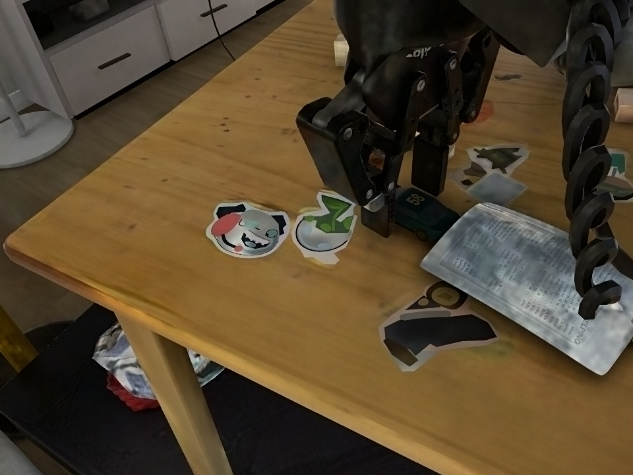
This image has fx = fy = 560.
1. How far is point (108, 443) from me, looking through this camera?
~33.7 inches.
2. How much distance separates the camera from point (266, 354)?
~11.8 inches.
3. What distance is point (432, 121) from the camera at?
~12.8 inches.
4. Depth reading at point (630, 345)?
~11.1 inches.
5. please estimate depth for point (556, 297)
~11.6 inches.
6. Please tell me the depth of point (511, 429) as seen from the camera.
~10.1 inches.
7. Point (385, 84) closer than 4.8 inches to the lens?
No.
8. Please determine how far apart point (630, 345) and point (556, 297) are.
~1.6 inches.
